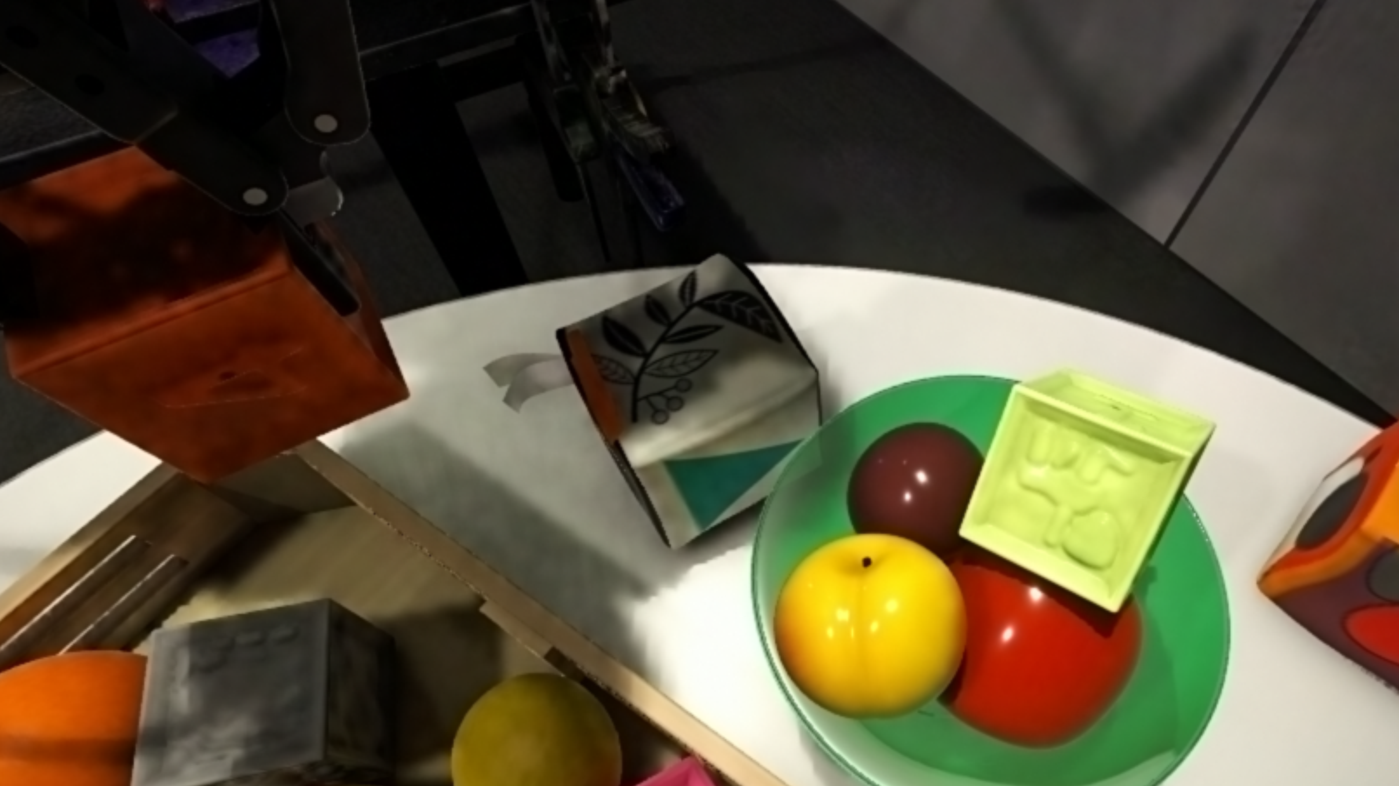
Q: distance the yellow-green block @ x=1099, y=487 and the multicoloured cube @ x=1398, y=621
I need it in inches.
A: 6.2 in
Q: How much jaw opening does the yellow-green block @ x=1099, y=487 require (inches)?
A: 2.2 in
Q: Planning a pinch grasp on the yellow apple @ x=873, y=607: how wide is it (inches)?
A: 2.4 in
Q: Which is closer to the camera if you compare the multicoloured cube @ x=1398, y=621 and the orange block @ x=132, y=345?
A: the orange block
